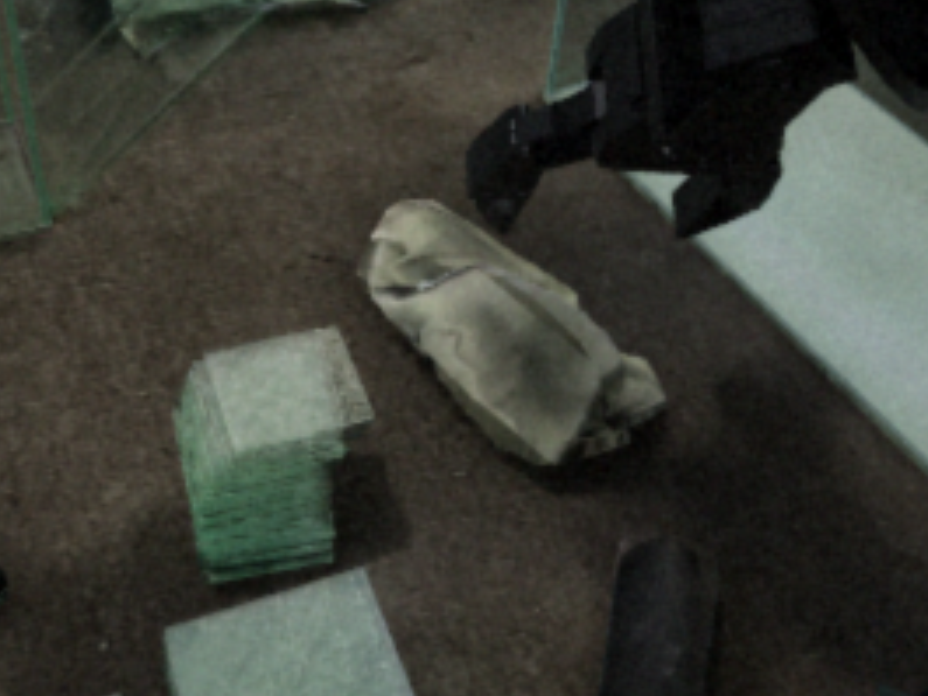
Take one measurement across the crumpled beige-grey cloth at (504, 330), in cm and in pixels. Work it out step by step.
Physical span ≈ 9.8 cm
Endpoints: (448, 390), (553, 280)
Span in the image = sqrt((553 - 448)^2 + (390 - 280)^2) = 152 px
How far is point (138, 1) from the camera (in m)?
1.016
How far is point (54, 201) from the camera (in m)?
0.858
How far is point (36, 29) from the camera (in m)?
1.009
